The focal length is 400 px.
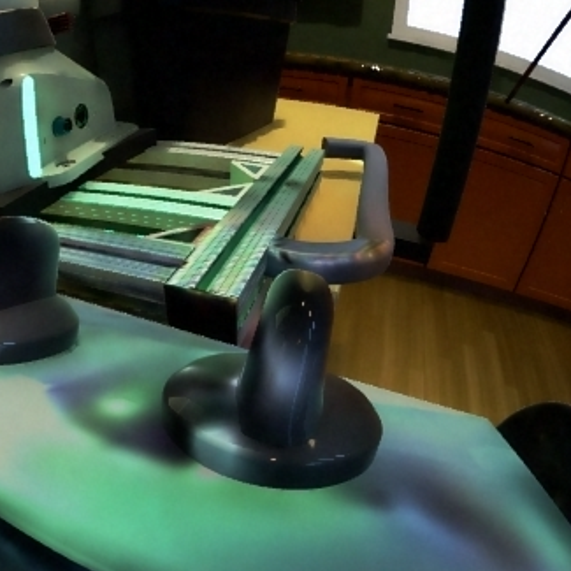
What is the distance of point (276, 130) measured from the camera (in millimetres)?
607

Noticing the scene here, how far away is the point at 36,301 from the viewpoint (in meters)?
0.094

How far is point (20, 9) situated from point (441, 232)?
14.99 inches

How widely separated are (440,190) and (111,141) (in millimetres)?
288

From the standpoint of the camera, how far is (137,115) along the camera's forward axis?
38.7cm

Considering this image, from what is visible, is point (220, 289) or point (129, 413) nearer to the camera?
point (129, 413)

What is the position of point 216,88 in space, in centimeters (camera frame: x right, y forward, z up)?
(-7.8, 43.7, 23.9)

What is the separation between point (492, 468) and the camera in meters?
0.074

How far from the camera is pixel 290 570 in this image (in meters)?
0.037

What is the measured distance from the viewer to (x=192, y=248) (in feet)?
0.711

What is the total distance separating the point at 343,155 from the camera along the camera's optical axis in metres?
0.435

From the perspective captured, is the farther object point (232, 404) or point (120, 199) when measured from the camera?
point (120, 199)

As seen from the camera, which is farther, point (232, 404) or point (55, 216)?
point (55, 216)

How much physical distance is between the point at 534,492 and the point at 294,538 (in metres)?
0.057

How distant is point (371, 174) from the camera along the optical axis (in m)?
0.344

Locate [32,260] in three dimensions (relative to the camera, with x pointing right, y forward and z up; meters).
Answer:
(-0.068, 0.092, 0.008)

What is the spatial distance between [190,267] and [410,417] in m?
0.138
